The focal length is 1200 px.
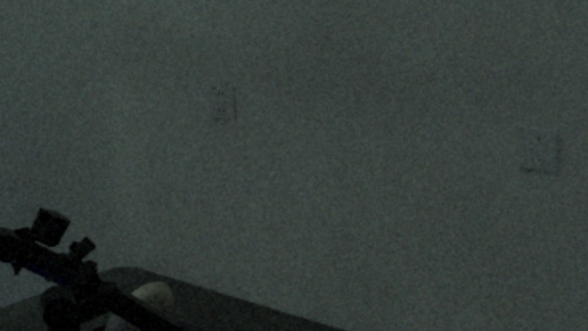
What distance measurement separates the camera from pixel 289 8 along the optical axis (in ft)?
8.862

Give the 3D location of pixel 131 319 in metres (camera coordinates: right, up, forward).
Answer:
(-0.265, -0.251, 1.955)

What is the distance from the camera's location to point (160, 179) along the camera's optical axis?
3.119 meters

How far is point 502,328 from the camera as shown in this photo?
8.237 feet

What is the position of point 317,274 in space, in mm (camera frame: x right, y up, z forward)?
(55, -254, 2821)

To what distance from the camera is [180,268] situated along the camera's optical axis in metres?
3.141

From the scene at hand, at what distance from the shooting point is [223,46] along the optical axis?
286.2cm

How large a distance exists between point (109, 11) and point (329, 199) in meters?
0.821

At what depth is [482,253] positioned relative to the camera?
250.3 centimetres

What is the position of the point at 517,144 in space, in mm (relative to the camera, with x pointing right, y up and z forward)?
(436, 42, 2391)

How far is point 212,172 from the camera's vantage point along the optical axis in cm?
298.2

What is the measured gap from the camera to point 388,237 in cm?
265.8

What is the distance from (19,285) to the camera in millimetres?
3661

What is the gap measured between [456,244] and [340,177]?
1.054 ft

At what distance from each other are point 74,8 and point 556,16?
56.31 inches
